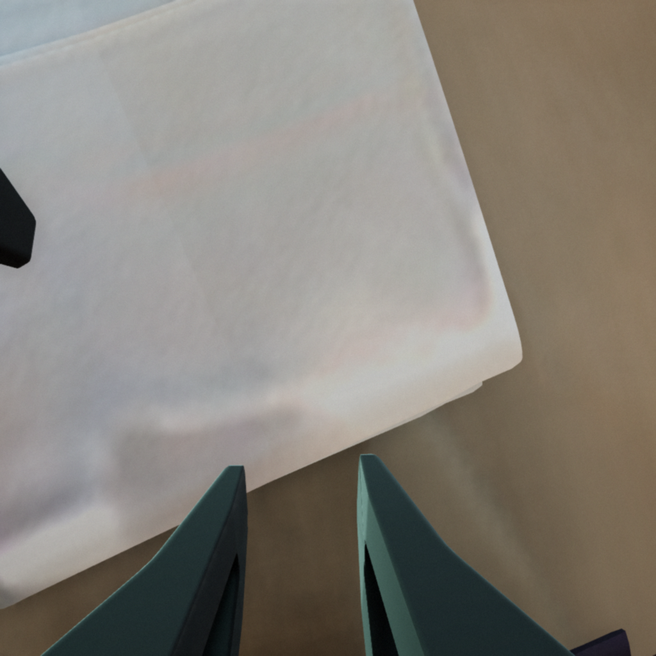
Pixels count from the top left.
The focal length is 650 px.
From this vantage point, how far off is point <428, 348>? From where the picture was taken, point <428, 348> is about 163 mm away.
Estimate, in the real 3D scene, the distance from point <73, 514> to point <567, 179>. Point <567, 179> lies at a distance from point <73, 514> of about 212 mm.
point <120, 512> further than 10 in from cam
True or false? False
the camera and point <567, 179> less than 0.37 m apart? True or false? True
